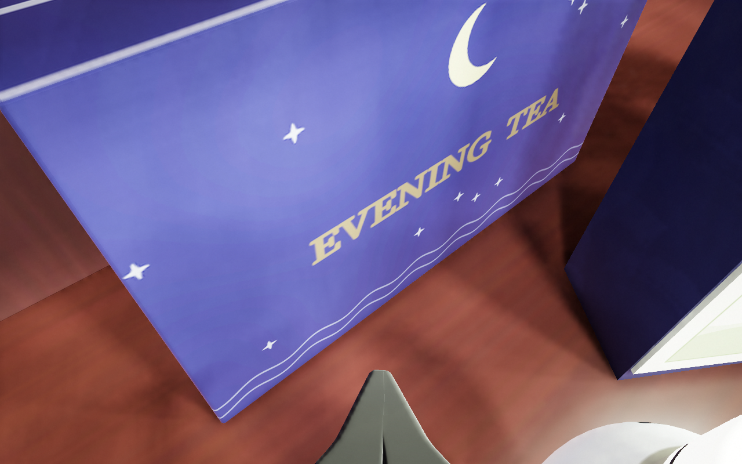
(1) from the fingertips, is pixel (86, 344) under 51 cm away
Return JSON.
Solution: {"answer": true}
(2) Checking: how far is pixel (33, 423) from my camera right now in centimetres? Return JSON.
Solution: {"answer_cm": 28.6}
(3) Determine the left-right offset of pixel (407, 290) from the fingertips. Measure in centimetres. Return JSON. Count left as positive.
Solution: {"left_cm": -2.2}
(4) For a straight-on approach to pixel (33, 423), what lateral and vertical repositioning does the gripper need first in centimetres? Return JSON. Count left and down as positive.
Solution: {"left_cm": 20.5, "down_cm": 14.3}
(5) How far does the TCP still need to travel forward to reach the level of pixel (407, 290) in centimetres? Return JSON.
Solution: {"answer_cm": 21.2}
